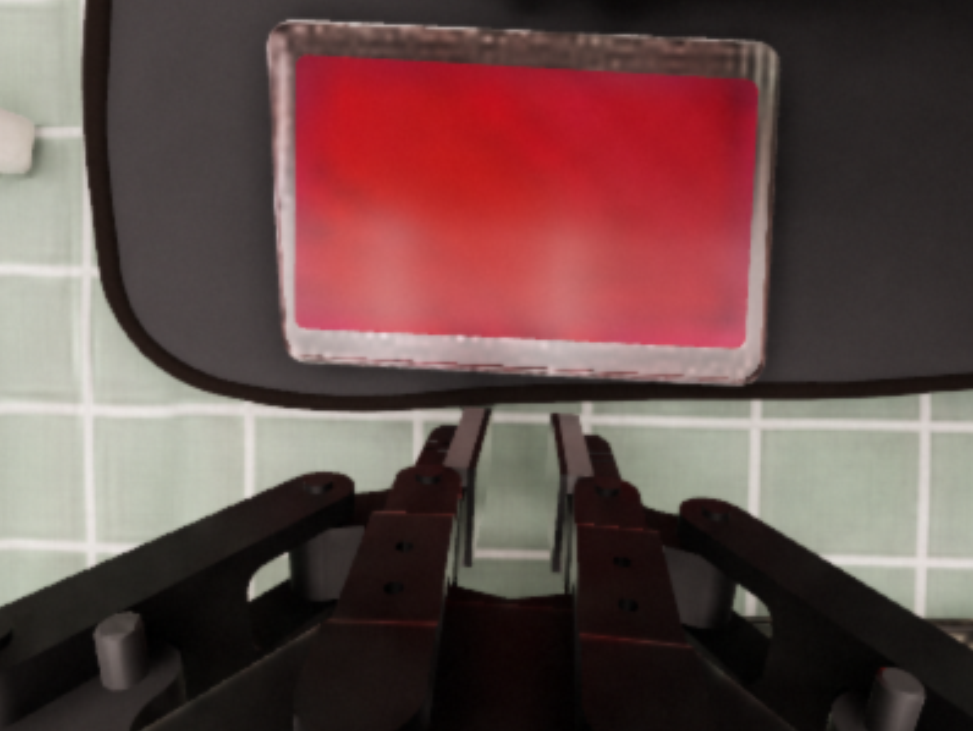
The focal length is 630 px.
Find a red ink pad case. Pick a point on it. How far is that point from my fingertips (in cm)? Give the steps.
Where the fingertips would meet: pixel (518, 460), depth ~ 15.4 cm
Red ink pad case: pixel (668, 187), depth ~ 16.0 cm
Ahead = object depth - fingertip depth = 16.0 - 15.4 = 0.6 cm
Right of the fingertips ~ 3.8 cm
Down from the fingertips ~ -6.8 cm
Total distance = sqrt(ahead**2 + right**2 + down**2) = sqrt(0.6**2 + 3.8**2 + (-6.8)**2) = 7.8 cm
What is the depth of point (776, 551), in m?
0.098
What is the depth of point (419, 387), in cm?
17.0
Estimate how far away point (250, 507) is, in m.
0.102
